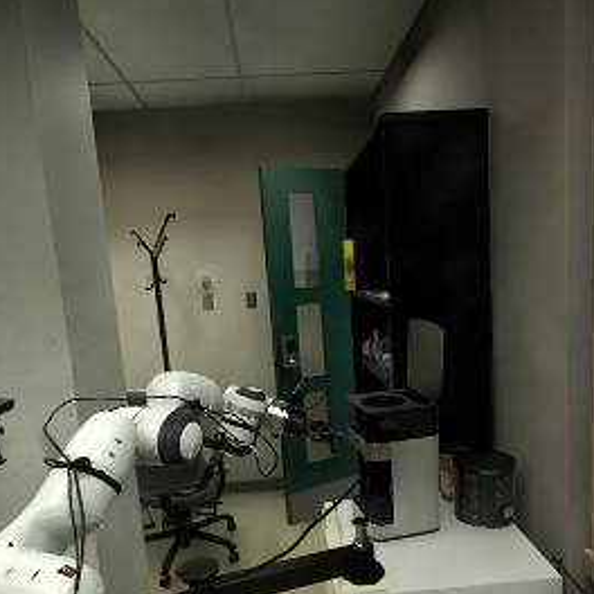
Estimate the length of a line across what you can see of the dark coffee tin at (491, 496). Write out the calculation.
Actual span ≈ 15.5 cm
Opposite edges: (455, 496), (514, 496)
Apparent span = 514 - 455 = 59 px
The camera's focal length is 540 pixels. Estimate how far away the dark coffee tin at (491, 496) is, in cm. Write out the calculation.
Depth = focal length * actual span / apparent span = 540 * 15.5 / 59 = 141.9 cm
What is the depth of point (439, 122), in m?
1.527
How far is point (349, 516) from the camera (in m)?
1.560
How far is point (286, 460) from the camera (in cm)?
320.5
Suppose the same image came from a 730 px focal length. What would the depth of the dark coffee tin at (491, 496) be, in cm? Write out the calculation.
Depth = focal length * actual span / apparent span = 730 * 15.5 / 59 = 191.8 cm
